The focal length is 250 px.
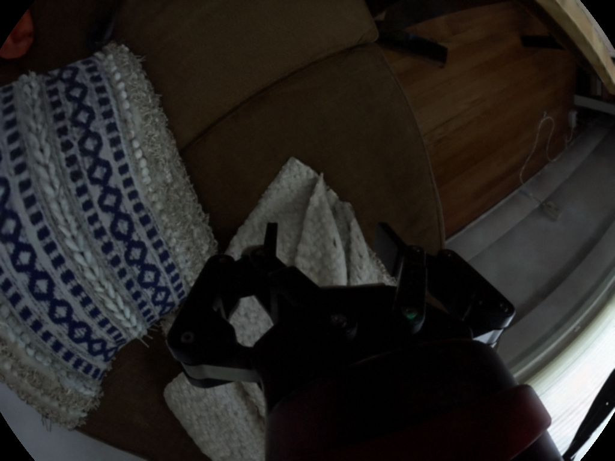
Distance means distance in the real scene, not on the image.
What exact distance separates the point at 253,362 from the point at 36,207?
1.041 ft

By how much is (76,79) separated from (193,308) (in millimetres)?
371

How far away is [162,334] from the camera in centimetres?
38.7

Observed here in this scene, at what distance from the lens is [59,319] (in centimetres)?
18.3

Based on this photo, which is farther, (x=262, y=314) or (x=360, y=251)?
(x=360, y=251)

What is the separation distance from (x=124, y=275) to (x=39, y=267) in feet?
0.419

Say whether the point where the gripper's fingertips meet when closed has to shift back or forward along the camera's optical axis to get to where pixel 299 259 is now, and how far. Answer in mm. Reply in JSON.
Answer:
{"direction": "forward", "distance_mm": 224}

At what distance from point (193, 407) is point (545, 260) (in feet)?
4.341

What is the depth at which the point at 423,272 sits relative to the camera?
0.099m

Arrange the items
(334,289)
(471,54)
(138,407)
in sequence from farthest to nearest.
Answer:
(471,54) > (138,407) > (334,289)

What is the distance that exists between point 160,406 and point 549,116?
1.996 m

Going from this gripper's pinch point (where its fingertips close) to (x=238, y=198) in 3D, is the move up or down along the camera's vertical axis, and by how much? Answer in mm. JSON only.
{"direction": "up", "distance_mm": 56}

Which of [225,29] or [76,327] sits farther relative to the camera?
[225,29]

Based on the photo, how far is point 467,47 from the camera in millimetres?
646

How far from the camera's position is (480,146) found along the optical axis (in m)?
0.892

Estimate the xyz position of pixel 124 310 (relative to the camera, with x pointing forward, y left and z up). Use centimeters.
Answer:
(26.8, 26.0, -11.3)

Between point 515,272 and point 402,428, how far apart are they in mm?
1207

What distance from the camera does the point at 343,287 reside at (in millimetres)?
101

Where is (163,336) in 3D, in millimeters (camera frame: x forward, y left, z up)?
(387, 278, -204)

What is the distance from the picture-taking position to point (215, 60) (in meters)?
0.294

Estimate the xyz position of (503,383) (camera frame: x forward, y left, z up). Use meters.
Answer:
(0.032, -0.040, -0.031)

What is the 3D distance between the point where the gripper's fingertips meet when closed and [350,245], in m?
0.255

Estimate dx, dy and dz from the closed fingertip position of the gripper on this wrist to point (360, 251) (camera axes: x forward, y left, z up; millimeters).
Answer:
(230, -76, -35)

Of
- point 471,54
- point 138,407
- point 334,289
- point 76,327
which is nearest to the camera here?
point 334,289

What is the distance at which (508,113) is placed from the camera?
801 millimetres

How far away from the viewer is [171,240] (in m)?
0.336

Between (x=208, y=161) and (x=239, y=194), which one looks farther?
(x=239, y=194)
